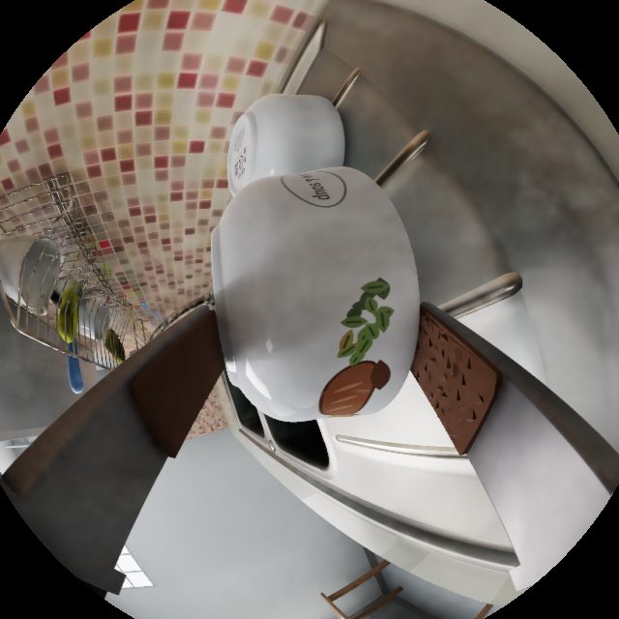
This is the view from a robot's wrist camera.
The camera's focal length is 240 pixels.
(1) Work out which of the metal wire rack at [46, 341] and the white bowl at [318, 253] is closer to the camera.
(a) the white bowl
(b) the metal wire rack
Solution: (a)
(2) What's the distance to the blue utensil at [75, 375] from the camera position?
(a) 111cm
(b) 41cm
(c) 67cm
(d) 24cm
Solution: (d)
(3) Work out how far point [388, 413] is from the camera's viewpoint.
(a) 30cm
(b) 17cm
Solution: (b)
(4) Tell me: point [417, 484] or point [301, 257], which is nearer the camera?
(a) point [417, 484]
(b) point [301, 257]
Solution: (b)
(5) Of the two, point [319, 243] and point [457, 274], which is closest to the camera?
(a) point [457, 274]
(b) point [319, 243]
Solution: (b)
